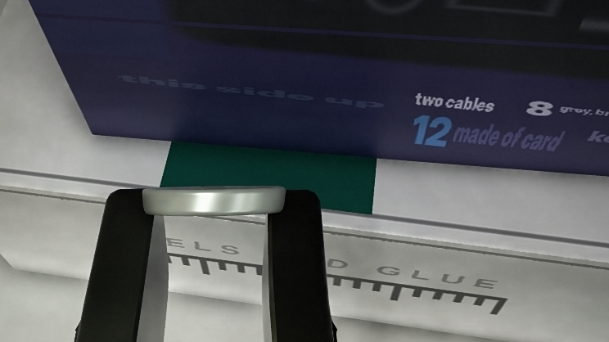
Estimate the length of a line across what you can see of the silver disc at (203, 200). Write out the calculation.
True size ≈ 1.8 cm
Opposite edges: (142, 200), (284, 200)
Apparent size = 284 - 142 = 142 px
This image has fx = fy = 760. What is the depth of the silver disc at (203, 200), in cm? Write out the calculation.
Distance = focal length × true size / apparent size = 760 × 1.8 / 142 = 9.6 cm
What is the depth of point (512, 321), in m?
0.225
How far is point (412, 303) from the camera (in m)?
0.227
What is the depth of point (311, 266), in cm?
9.1
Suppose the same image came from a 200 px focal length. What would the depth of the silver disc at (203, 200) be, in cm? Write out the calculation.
Distance = focal length × true size / apparent size = 200 × 1.8 / 142 = 2.5 cm
